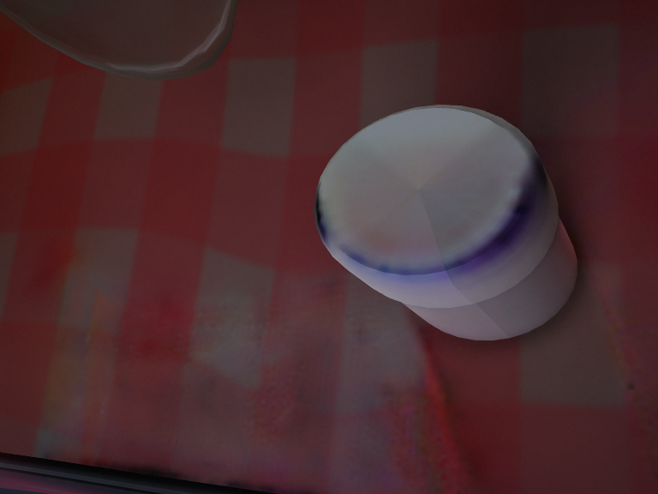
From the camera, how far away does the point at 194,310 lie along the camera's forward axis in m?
0.29

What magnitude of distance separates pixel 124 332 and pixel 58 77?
128mm

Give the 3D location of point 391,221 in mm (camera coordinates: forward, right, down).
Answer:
(190, 15, -6)

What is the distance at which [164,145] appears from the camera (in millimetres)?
320

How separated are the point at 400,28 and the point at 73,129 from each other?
0.15m

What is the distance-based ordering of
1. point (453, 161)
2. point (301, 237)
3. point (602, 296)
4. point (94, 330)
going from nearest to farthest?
1. point (453, 161)
2. point (602, 296)
3. point (301, 237)
4. point (94, 330)

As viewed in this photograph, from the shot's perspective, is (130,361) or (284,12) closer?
(130,361)

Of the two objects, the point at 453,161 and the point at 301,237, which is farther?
the point at 301,237

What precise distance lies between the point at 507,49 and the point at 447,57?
21 millimetres

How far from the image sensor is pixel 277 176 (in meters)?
0.29

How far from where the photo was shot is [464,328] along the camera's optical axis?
0.23 m

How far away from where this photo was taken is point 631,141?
9.63 inches

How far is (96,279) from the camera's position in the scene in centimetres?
31.4

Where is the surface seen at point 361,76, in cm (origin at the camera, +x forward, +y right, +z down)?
(29.2, 1.2, -6.1)

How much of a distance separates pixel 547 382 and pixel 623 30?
114 mm

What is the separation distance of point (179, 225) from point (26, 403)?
0.09 meters

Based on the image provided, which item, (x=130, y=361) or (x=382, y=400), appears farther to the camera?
(x=130, y=361)

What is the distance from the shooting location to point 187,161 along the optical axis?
31.3 cm

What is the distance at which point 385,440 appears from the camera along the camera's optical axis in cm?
24.7

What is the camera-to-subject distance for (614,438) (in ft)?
0.73

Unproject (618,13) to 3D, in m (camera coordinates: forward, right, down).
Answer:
(0.259, 0.092, -0.074)

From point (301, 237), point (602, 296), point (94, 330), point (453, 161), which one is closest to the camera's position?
point (453, 161)

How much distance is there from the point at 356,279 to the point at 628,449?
0.10 metres
